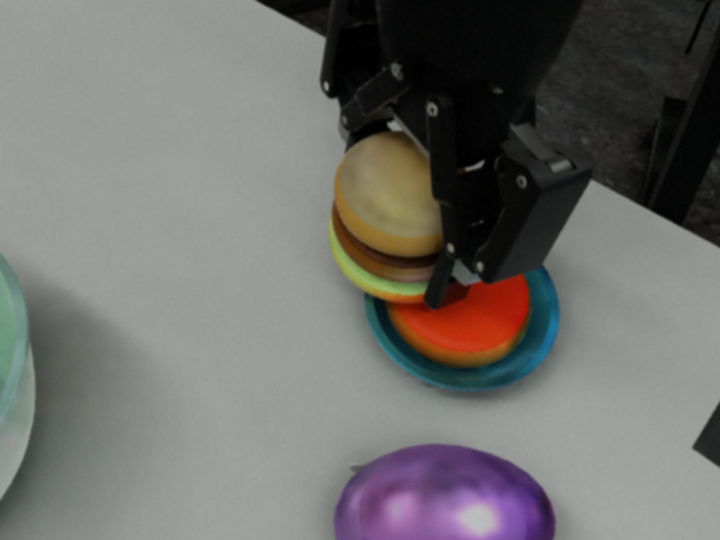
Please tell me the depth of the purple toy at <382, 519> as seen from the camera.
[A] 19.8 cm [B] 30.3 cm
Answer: B
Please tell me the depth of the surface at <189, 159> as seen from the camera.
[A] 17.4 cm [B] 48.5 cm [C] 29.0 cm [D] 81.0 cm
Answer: B
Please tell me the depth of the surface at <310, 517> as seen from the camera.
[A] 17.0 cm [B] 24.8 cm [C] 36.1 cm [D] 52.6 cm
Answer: C
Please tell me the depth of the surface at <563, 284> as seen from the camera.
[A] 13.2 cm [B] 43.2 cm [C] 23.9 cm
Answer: B
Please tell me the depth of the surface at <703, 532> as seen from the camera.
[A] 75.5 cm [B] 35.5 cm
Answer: B
